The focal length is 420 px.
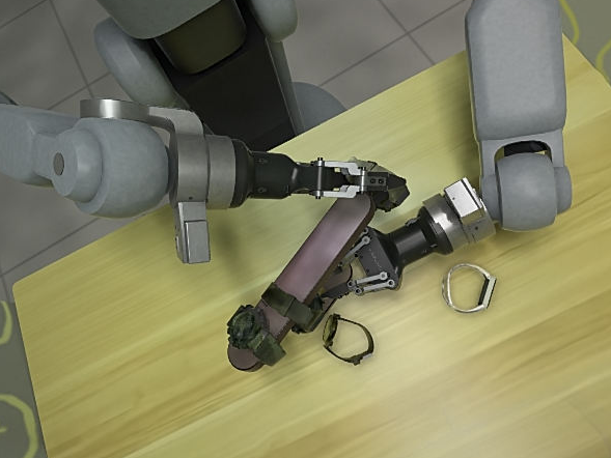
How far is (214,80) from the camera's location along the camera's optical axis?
0.641 meters

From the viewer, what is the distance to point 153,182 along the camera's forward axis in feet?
1.221

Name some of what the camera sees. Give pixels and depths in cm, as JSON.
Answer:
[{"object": "white fitness band", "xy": [492, 280], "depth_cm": 56.8}, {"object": "dark digital watch", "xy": [308, 323], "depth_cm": 47.2}]

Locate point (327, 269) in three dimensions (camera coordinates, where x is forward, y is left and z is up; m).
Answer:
(0.476, -0.024, -0.046)

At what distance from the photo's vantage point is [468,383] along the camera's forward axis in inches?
21.82

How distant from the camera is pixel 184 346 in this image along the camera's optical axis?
63.8cm

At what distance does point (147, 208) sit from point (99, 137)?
0.074m

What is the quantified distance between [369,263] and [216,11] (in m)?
0.378

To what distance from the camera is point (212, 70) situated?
0.622 meters

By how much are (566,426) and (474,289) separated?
0.194m

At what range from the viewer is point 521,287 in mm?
577

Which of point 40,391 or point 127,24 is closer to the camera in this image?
point 127,24

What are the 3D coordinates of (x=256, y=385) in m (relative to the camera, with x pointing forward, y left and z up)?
(0.602, 0.069, -0.224)

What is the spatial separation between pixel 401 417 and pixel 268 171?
1.219 ft

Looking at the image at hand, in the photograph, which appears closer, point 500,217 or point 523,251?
point 500,217

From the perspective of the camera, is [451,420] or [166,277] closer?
[451,420]

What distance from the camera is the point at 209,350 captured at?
0.630m

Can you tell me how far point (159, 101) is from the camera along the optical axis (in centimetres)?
61.4
